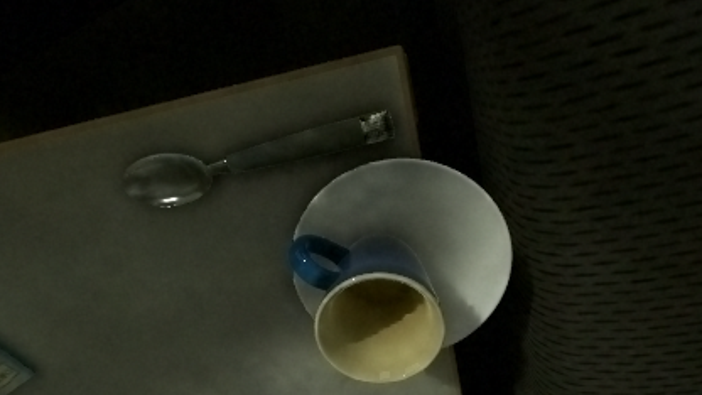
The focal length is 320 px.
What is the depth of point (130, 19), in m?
0.56
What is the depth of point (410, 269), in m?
0.16
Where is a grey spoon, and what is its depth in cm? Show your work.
Position in the image: (167, 188)
Edge pixels: (123, 188), (394, 134)
Span in pixels = √((394 - 123)² + (188 - 134)²) = 276 px
Real span ≈ 16.6 cm
Distance from the camera = focal length · real span / span in pixels = 320 · 16.6 / 276 = 19.2 cm
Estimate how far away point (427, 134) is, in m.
0.63
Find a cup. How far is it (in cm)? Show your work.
Position in the image: (407, 330)
Edge pixels: (351, 244), (398, 381)
Span in pixels = √((398 - 351)² + (381 - 244)²) = 145 px
Real span ≈ 7.6 cm
Distance from the camera = focal length · real span / span in pixels = 320 · 7.6 / 145 = 16.8 cm
